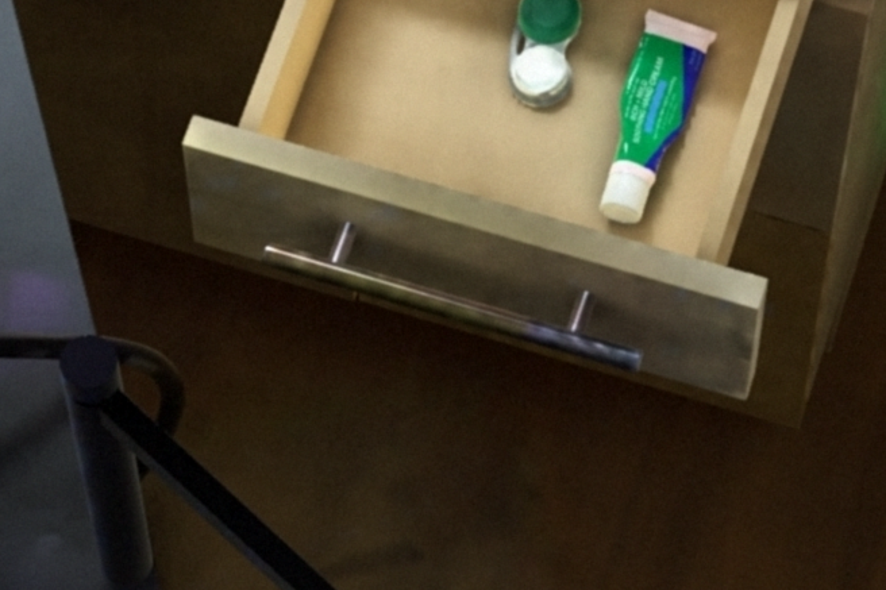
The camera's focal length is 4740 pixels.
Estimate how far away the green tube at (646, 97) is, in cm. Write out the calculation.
Physical size ≈ 3.6 cm
Opposite edges: (622, 89), (687, 112)
Size in pixels = √((687 - 622)² + (112 - 89)²) = 69 px
Depth = focal length · physical size / size in pixels = 4740 · 3.6 / 69 = 247.3 cm
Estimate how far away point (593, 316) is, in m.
2.390
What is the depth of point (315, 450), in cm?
313.6
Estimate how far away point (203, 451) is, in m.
3.135
